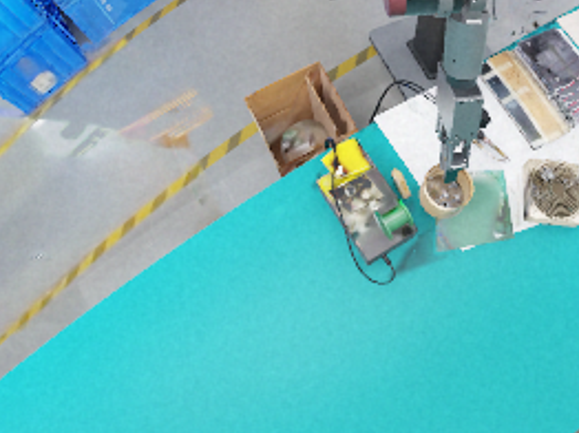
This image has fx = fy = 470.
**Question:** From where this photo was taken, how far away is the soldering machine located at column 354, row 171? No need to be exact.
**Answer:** 31 inches

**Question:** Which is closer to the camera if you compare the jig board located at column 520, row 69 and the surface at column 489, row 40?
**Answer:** the jig board located at column 520, row 69

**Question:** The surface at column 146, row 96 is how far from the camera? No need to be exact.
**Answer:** 74 inches

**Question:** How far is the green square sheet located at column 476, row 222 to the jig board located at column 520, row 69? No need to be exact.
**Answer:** 14 inches

